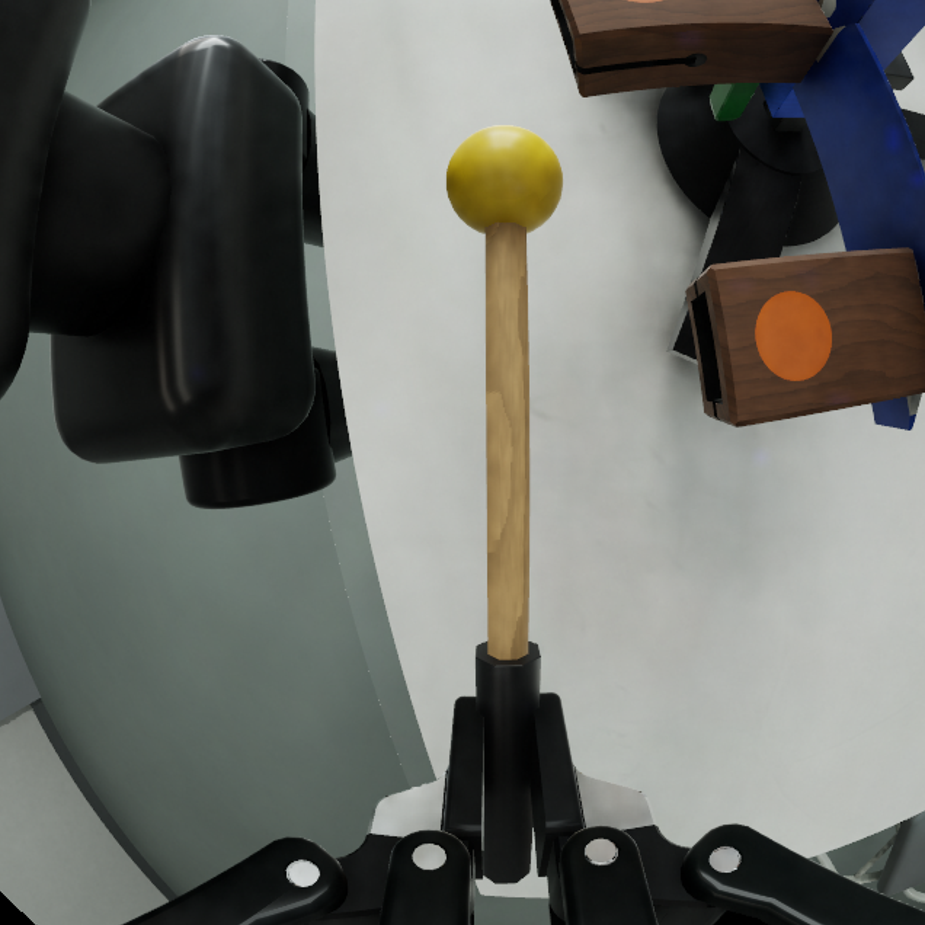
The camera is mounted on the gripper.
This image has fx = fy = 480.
**Robot self-check: advance 3.5 centimetres in gripper direction; still short of the block at column 710, row 22? Answer yes or no.**
no

**you're the gripper. is the long bar at column 873, row 141 less than 10 centimetres from your fingertips? Answer yes or no.**
no

**Alignment to the smallest block at column 847, row 341, two components please: lateral and vertical. Use cm. Leave out the unit. Count right and down as positive.**
(+7.7, -8.7)

**Which way, and how far, should the hand shift sideways to be centered on the block at column 710, row 22? Use cm. Leave out the unit. Count right as positive.**
+5.2

**What's the remaining forward stroke to the smallest block at column 847, row 341? Use cm. Leave out the unit.**
0.7

**In the gripper's own coordinates, how far up or down is the block at column 710, row 22 from its approach axis? Use cm. Leave out the unit. Use signs: + is down.**
-16.8

